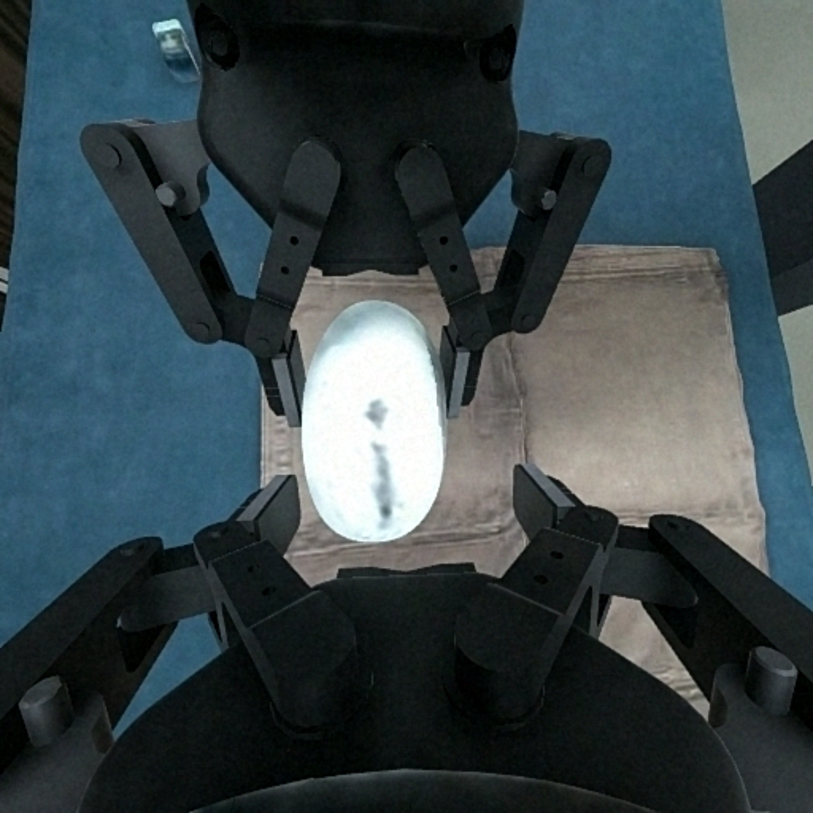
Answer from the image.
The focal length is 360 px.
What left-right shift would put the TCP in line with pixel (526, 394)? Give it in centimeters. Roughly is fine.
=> Looks like 11 cm to the right.
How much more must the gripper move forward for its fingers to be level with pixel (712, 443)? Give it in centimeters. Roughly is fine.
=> Close to 16 cm.
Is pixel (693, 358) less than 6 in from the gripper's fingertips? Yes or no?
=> No
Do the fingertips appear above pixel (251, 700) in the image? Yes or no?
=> Yes.
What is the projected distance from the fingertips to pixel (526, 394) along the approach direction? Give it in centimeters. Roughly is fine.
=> Close to 17 cm.
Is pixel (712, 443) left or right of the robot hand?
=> My answer: right.
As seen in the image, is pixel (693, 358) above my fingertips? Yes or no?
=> Yes.
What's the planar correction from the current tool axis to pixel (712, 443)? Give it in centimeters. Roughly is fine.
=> It's 27 cm to the right and 3 cm down.
